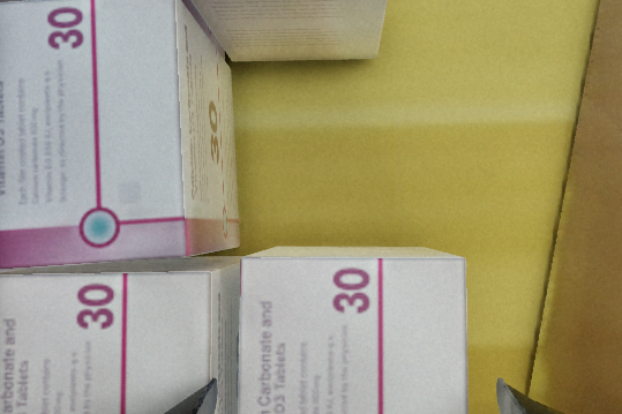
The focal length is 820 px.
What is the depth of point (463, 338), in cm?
18.0
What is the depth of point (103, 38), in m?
0.188
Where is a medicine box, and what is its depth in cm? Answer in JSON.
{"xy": [397, 349], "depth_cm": 17.9}
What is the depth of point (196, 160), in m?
0.202
